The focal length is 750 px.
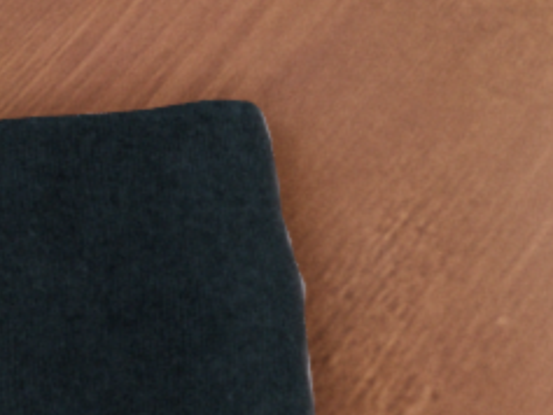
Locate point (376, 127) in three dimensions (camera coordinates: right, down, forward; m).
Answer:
(0.020, -0.016, 0.153)

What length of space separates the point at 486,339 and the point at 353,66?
62 millimetres

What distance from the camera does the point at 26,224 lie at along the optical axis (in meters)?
0.136

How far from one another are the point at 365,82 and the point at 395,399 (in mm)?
64

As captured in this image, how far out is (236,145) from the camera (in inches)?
5.48

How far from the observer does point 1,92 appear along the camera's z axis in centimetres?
16.6

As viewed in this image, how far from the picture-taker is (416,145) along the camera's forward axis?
0.150 m

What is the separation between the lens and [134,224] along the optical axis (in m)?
0.132

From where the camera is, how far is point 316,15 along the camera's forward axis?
16.5cm

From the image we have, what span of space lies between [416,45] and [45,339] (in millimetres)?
95

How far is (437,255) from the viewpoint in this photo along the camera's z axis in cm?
14.2

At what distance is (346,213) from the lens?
146 mm

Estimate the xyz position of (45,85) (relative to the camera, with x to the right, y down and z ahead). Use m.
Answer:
(-0.053, -0.028, 0.165)

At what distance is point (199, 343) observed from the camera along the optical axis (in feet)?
0.393

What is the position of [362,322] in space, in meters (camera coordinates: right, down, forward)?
(0.015, 0.021, 0.138)

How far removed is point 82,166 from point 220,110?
0.028 meters
